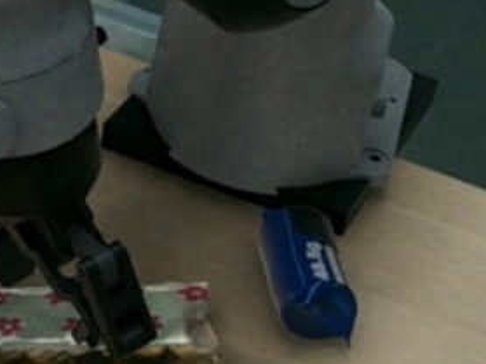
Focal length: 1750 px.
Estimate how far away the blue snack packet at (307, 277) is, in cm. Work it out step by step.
Actual span ≈ 4.6 cm
Edges: (270, 290), (343, 265)
Span in the image = √((343 − 270)² + (290 − 265)²) = 77 px
Depth = focal length × actual span / span in the image = 1750 × 4.6 / 77 = 104.5 cm
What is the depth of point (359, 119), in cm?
112.4
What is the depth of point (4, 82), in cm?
78.6
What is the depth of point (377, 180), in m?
1.156
